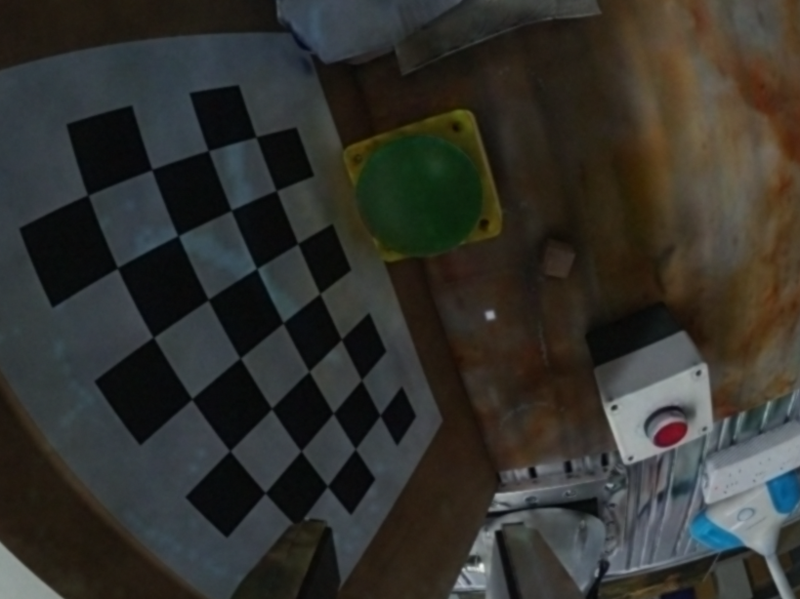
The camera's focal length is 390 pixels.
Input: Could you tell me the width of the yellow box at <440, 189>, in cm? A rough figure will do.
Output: 7
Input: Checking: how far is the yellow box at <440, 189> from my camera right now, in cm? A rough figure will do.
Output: 17
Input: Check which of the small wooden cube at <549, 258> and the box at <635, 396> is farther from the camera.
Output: small wooden cube
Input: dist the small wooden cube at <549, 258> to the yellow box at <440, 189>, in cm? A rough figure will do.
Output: 11
